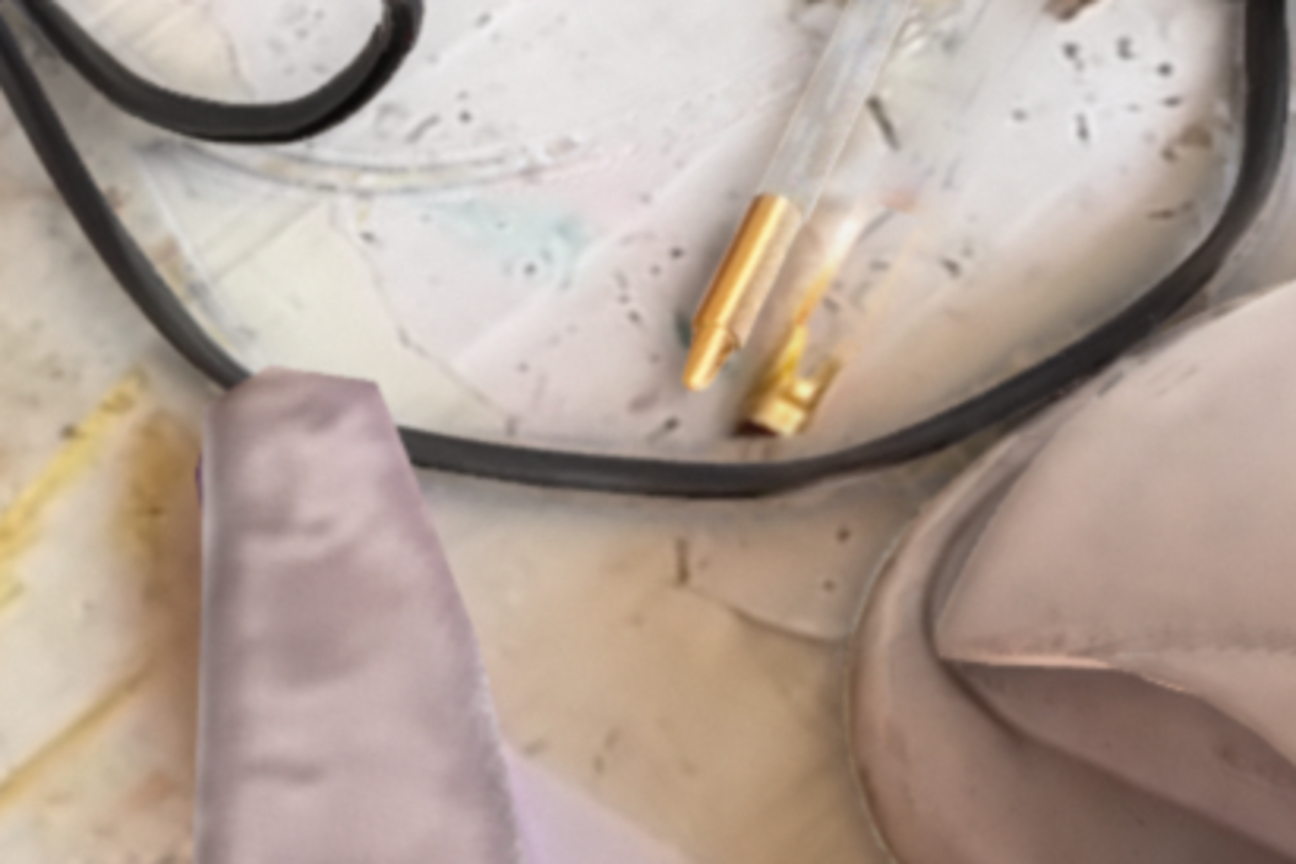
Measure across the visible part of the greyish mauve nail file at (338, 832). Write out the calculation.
Actual span ≈ 2.3 cm
Edges: (193, 832), (520, 832)
Span in the image = 520 − 193 = 327 px
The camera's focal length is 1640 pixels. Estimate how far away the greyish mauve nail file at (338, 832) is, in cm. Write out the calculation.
Depth = focal length × actual span ÷ span in the image = 1640 × 2.3 ÷ 327 = 11.5 cm
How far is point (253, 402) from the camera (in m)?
0.128
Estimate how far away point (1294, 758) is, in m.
0.141
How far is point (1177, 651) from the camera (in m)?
0.155
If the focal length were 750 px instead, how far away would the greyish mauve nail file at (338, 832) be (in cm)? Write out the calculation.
Depth = focal length × actual span ÷ span in the image = 750 × 2.3 ÷ 327 = 5.3 cm
